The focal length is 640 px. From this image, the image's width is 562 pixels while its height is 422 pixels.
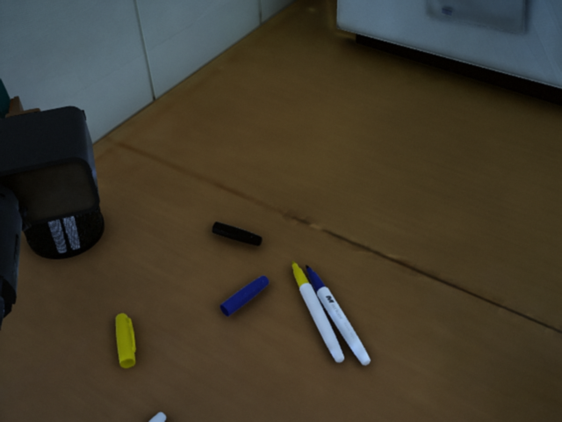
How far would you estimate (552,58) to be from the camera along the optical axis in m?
0.774

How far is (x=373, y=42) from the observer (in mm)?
942

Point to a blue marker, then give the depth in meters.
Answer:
[352,341], 0.556 meters

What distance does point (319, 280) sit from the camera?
23.95 inches

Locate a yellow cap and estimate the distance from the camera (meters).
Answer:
[122,321], 0.577 meters

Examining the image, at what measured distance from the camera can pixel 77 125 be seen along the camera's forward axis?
487 millimetres

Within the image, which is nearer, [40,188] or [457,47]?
[40,188]

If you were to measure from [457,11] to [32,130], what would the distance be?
21.95 inches

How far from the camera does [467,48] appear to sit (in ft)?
2.734

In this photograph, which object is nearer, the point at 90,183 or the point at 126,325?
the point at 90,183

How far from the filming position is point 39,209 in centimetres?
46.0

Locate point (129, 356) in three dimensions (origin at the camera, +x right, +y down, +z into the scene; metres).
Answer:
(-0.130, 0.125, 0.549)

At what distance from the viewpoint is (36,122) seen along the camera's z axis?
0.492 m

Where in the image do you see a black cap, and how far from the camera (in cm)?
[235,234], 65.3 cm

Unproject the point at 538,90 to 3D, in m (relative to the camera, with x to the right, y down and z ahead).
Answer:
(0.335, -0.156, 0.832)

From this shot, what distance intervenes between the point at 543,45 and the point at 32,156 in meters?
0.609

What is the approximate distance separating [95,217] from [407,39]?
49.1cm

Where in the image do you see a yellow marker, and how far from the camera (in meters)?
(318, 309), 0.581 meters

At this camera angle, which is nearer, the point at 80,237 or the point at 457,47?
the point at 80,237

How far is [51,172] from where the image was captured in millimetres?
446

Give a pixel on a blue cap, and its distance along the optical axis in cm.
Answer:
(238, 302), 59.1 cm

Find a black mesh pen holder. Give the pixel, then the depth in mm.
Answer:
(96, 222), 688 mm

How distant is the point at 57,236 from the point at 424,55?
55.9 centimetres
